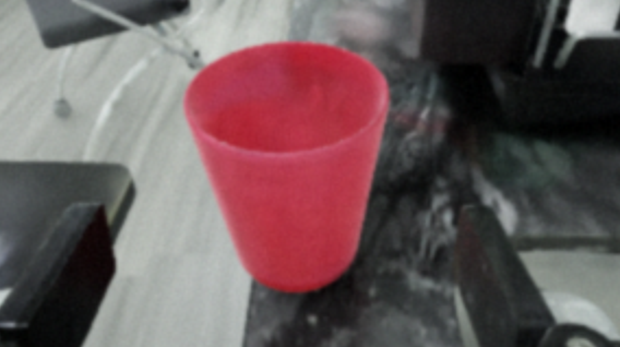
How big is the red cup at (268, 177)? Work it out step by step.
True size ≈ 10.1 cm
Edges: (248, 272), (299, 41)
Size in pixels = √((299 - 248)² + (272 - 41)²) = 237 px
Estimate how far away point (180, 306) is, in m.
1.19
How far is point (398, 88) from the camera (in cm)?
34.4
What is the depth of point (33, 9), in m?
1.33
